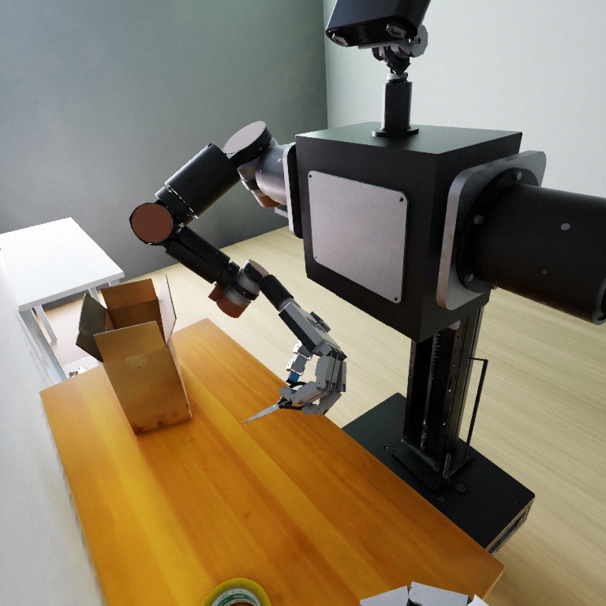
<question>The spot at x=187, y=248 closer than 13 in to the lens?</question>
<answer>no</answer>
<question>Measured from the camera, is the spot at x=312, y=168 farther than the spot at x=148, y=223?</question>
<answer>no</answer>
<question>Note to self: check how much farther the spot at x=385, y=458 is from the camera than the black handled scissors @ x=283, y=405. Use inches. A rough figure will do.</question>
<answer>15</answer>
<question>distance from camera to the brown cardboard box @ x=141, y=327 (inches)? A rough figure will do.</question>
<answer>30</answer>
<question>From where this photo was taken, how far away is the spot at x=313, y=331 (inches)? A rough figure will do.</question>
<answer>29</answer>
<question>Depth of the spot at x=422, y=319 from the viewer (inches)? A rough figure will do.</question>
<answer>23</answer>
<question>The spot at x=325, y=166 — depth (inches)? A rough figure will do.</question>
<answer>25</answer>
